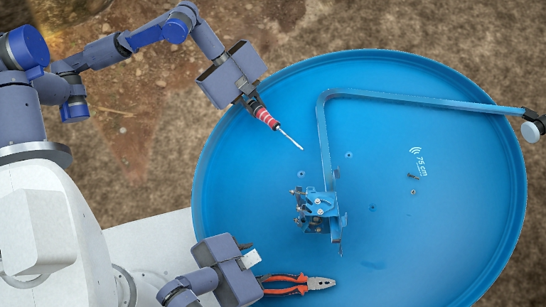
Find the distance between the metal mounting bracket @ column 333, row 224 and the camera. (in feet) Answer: Approximately 5.0 ft.
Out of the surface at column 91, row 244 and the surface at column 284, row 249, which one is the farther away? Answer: The surface at column 284, row 249.
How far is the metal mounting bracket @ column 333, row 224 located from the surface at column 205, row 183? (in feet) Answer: Approximately 1.2 ft.
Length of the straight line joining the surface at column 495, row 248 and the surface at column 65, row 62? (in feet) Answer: Approximately 3.5 ft.
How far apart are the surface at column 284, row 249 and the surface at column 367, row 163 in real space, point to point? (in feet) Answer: Approximately 0.9 ft.
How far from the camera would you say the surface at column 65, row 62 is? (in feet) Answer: Approximately 5.6 ft.
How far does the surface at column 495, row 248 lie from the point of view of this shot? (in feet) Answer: Approximately 5.4 ft.
